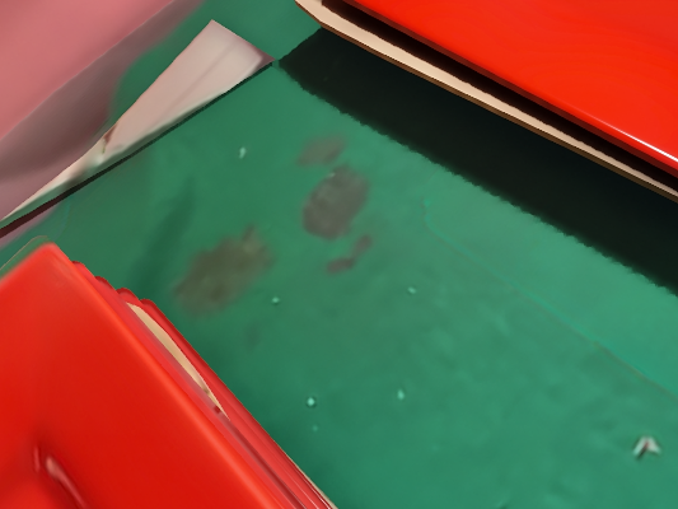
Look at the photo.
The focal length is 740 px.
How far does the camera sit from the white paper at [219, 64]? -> The white paper at [219, 64] sits about 320 millimeters away.
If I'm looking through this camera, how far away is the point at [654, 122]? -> Roughly 230 millimeters from the viewpoint.
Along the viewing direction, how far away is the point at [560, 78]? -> The camera is 245 millimeters from the point at [560, 78].
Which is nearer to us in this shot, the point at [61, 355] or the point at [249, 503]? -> Looks like the point at [249, 503].
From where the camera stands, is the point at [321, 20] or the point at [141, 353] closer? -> The point at [141, 353], by the look of it.
